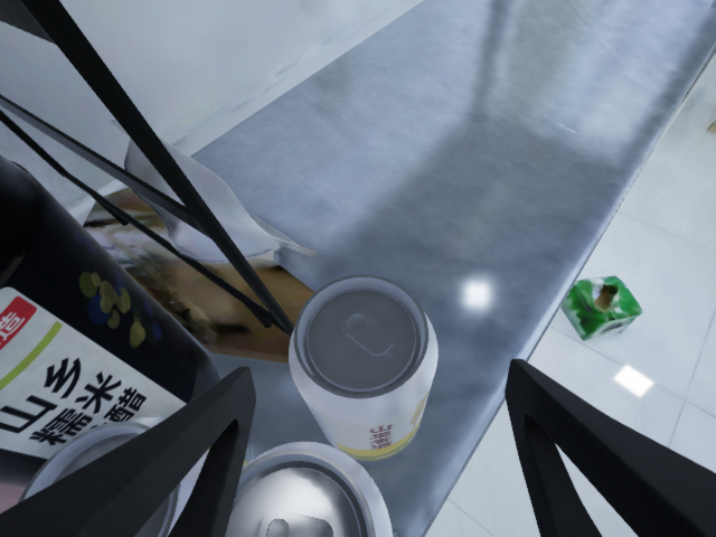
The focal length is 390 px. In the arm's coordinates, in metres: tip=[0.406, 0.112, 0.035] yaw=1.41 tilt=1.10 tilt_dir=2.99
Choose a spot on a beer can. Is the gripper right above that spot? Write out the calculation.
Beer can: pixel (385, 347)
Spot straight below the gripper: (379, 416)
Error right in the picture ≈ 0.002 m
Error up in the picture ≈ 0.025 m
Picture right, in the arm's axes = (cos(yaw), sin(yaw)) = (cos(1.41), sin(1.41)) = (0.160, 0.987)
Picture up, in the arm's axes = (-sin(yaw), cos(yaw)) = (-0.987, 0.160)
Move = error right × picture right + error up × picture up = 0.002 × (0.160, 0.987) + 0.025 × (-0.987, 0.160) = (-0.024, 0.006) m
New position = tip + move = (0.406, 0.112) + (-0.024, 0.006) = (0.382, 0.118) m
Length of the move = √((-0.024)² + 0.006²) = 0.025 m
Lined up (within 0.02 m)? 0.025 ≥ 0.02, so no
